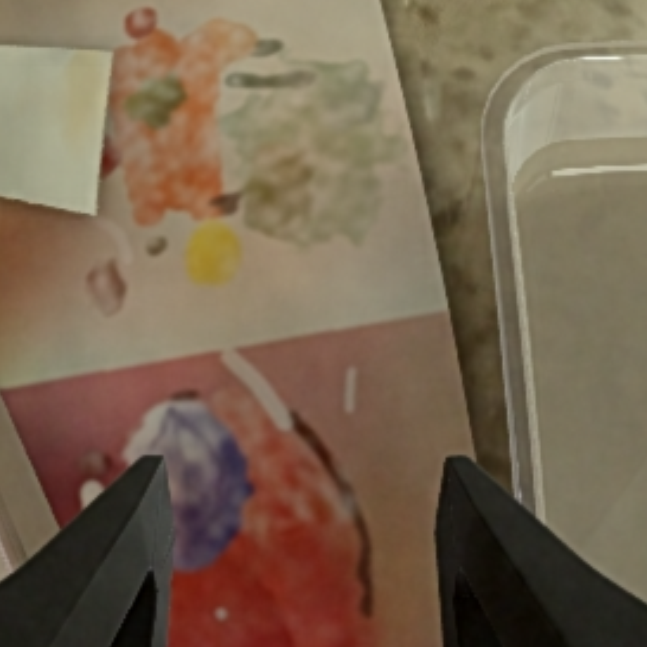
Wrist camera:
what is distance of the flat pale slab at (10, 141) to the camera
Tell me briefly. Depth: 23.5 cm.
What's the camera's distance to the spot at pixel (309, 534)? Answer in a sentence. I'd say 19.8 cm.
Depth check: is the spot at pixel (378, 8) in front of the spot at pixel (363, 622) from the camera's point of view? no
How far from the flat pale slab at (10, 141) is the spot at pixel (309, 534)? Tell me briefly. Around 15.5 cm, point to point.
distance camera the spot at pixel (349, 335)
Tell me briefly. Maybe 20.9 cm.
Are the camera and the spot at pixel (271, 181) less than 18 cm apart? no
